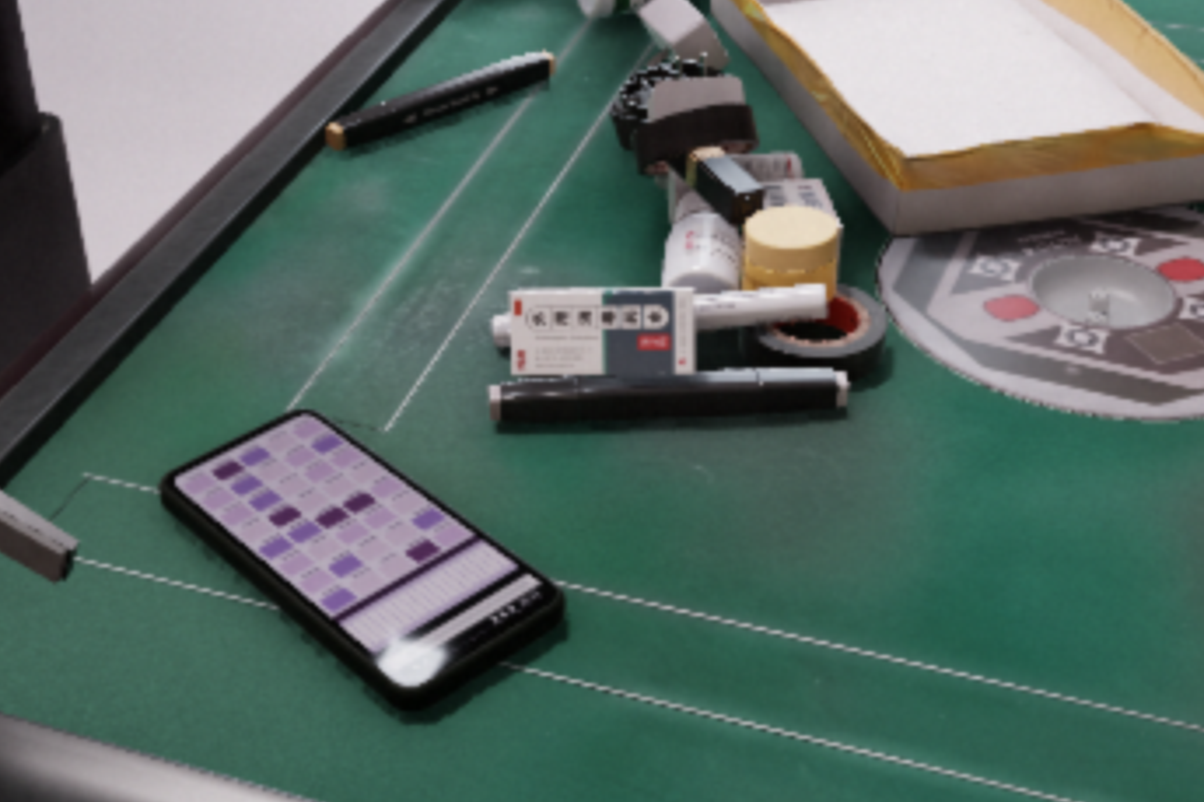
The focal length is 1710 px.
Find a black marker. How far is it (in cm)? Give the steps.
Position in the image: (694, 401)
Opposite edges: (581, 399), (759, 392)
Size in the image = √((759 − 581)² + (399 − 392)²) = 178 px
Actual size ≈ 7.3 cm
Distance = focal length × actual size / size in the image = 1710 × 7.3 / 178 = 70.1 cm
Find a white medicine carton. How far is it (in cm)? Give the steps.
Position in the image: (628, 313)
Opposite edges: (511, 330), (693, 330)
Size in the image = 693 − 511 = 182 px
Actual size ≈ 7.5 cm
Distance = focal length × actual size / size in the image = 1710 × 7.5 / 182 = 70.5 cm
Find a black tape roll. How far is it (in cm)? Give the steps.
Position in the image: (729, 124)
Opposite edges: (633, 152), (755, 122)
Size in the image = √((755 − 633)² + (152 − 122)²) = 126 px
Actual size ≈ 5.9 cm
Distance = focal length × actual size / size in the image = 1710 × 5.9 / 126 = 80.1 cm
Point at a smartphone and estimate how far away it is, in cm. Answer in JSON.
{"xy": [439, 635], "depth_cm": 59.7}
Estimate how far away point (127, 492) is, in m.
0.690
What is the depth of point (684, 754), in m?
0.565
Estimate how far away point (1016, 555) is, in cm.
63.8
